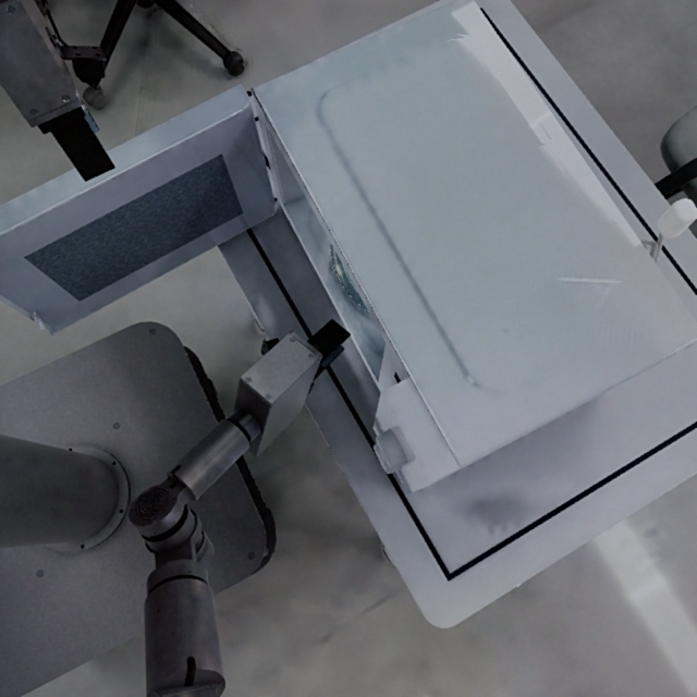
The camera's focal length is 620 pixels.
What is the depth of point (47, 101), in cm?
48.1
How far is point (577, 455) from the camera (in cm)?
80.6
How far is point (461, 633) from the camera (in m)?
1.470
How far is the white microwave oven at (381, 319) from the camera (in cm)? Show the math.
True size ≈ 44.2 cm
Endpoints: (261, 83), (458, 470)
Size in pixels = √((458 − 261)² + (470 − 83)²) = 434 px
Distance from the camera = focal length × true size / size in pixels = 620 × 44.2 / 434 = 63.1 cm
